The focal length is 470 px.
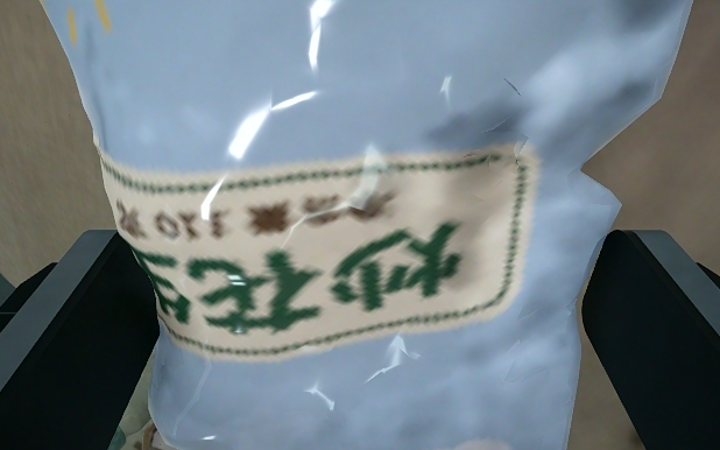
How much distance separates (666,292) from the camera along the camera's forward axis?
6.2 centimetres

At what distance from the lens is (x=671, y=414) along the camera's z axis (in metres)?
0.06

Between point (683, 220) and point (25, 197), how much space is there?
0.40 meters

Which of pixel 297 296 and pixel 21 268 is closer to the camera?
pixel 297 296

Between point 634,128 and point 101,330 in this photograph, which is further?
point 634,128

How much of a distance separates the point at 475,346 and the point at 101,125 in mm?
66

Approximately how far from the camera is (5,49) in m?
0.27

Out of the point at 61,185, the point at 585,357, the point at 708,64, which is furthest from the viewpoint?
the point at 61,185

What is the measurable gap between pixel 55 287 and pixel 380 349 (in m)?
0.05

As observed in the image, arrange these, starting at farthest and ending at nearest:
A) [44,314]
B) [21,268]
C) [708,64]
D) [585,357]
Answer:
[21,268], [585,357], [708,64], [44,314]

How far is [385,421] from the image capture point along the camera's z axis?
81 millimetres

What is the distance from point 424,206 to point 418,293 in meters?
0.02

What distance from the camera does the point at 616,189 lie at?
0.18m

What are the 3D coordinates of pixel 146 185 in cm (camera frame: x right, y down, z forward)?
(-2.7, -0.5, 6.1)

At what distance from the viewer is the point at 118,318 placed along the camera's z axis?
7.0cm

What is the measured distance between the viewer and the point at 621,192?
0.18 metres

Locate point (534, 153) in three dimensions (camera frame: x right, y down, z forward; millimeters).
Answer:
(23, -10, 63)

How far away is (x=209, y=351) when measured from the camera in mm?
75

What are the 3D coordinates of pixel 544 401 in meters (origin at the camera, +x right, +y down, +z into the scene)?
(0.033, 0.032, 0.084)

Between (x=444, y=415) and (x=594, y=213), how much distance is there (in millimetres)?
42

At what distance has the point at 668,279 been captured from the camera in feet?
0.21

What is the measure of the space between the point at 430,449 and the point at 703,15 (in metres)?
0.15

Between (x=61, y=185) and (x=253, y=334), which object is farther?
(x=61, y=185)
